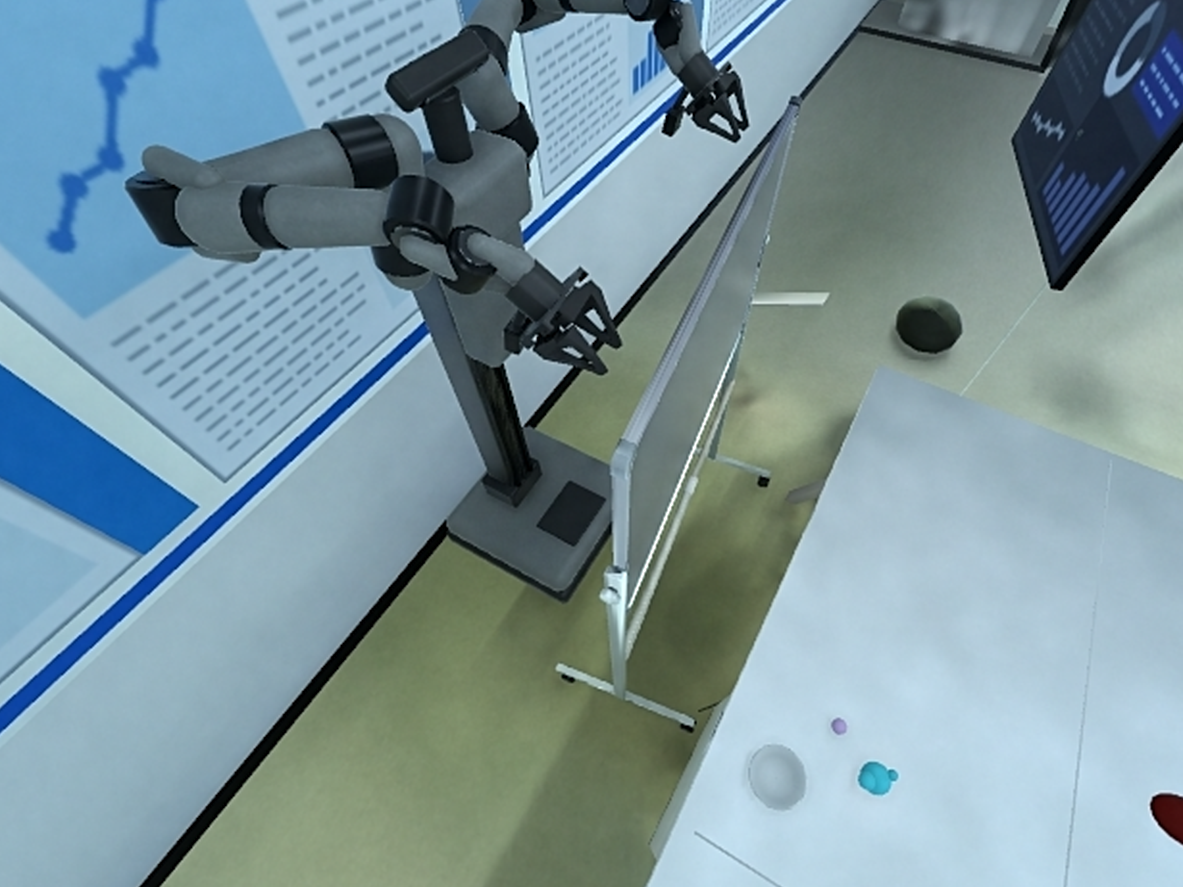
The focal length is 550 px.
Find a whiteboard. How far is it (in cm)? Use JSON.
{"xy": [639, 456], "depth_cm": 66.8}
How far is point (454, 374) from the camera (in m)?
1.361
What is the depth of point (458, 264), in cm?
56.9
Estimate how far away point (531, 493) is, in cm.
186.4
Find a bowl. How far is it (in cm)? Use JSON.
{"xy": [768, 784], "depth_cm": 95.8}
